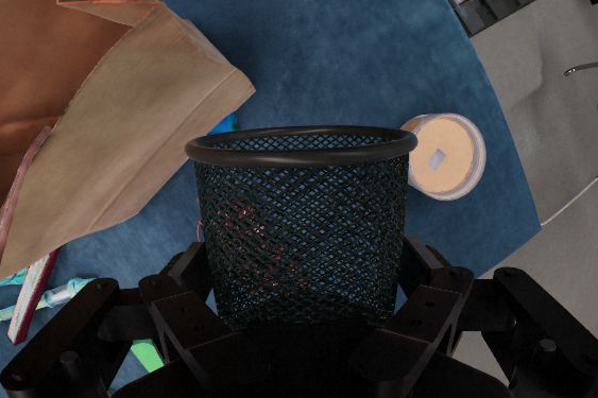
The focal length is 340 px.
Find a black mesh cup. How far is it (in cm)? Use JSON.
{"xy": [347, 156], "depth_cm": 8.9}
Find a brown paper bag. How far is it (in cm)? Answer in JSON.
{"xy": [101, 100], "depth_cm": 13.4}
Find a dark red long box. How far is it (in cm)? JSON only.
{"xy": [38, 279], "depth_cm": 36.1}
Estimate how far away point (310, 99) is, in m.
0.367
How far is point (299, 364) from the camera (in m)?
0.064
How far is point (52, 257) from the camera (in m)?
0.369
